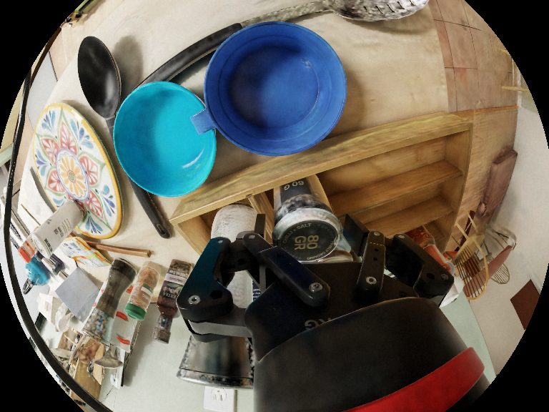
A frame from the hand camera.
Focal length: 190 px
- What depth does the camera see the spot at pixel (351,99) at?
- Approximately 16.6cm.
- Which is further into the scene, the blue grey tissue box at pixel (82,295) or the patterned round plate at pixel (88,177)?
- The blue grey tissue box sits farther back.
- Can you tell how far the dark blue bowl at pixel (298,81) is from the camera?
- 15.6cm, roughly.
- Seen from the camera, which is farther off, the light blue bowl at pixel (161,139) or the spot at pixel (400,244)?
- The light blue bowl at pixel (161,139) is the more distant one.
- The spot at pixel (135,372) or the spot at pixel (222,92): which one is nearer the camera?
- The spot at pixel (222,92) is the nearer one.
